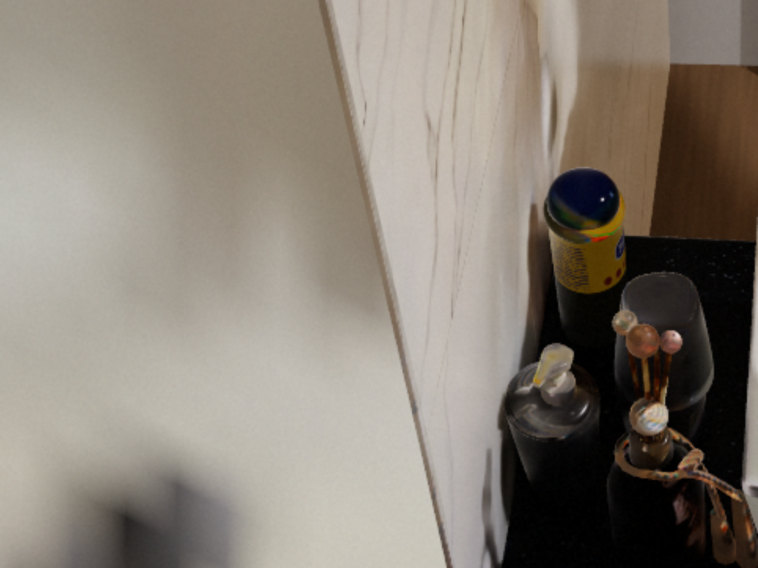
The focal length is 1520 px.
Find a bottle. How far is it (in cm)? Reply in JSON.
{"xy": [593, 288], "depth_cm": 137.3}
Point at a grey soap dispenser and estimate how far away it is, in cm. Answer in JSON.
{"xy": [560, 474], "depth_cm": 127.7}
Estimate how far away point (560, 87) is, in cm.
150.1
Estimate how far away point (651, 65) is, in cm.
251.6
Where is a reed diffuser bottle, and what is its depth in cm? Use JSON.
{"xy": [670, 524], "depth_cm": 119.8}
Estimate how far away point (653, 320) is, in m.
1.216
